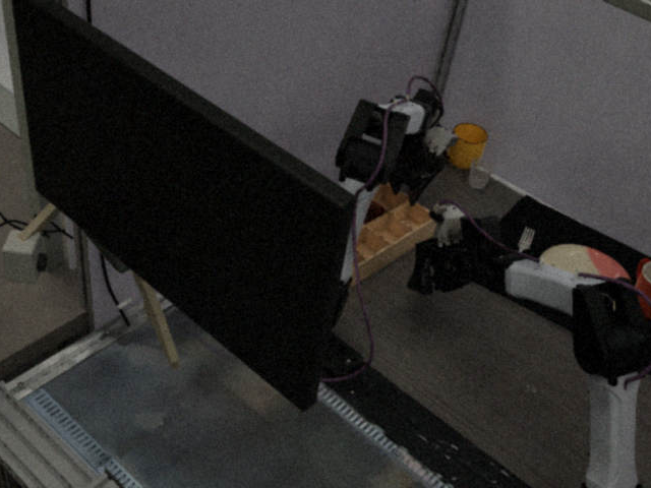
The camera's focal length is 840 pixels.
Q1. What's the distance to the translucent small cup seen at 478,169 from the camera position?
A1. 2.08 meters or so.

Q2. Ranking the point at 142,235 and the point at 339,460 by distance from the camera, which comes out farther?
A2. My answer is the point at 339,460.

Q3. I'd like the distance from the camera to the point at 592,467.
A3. Roughly 1.28 meters.

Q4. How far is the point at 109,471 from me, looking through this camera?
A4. 1.37 meters or so.

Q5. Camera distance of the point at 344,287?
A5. I'd estimate 1.52 meters.

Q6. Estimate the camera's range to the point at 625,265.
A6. The depth is 1.92 meters.

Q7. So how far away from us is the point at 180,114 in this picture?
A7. Somewhere near 0.89 meters.

